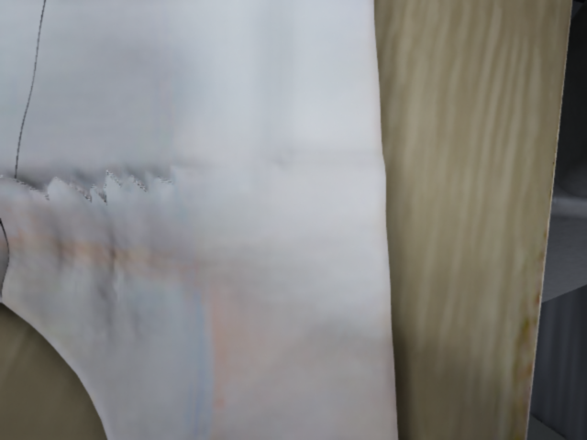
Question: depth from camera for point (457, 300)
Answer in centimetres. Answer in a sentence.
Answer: The depth is 13.2 cm.

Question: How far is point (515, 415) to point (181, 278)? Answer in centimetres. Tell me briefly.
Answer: 8.5 cm or so.

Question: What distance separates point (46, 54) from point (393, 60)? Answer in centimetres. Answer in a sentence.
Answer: My estimate is 9.6 cm.

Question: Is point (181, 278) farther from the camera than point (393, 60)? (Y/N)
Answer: N

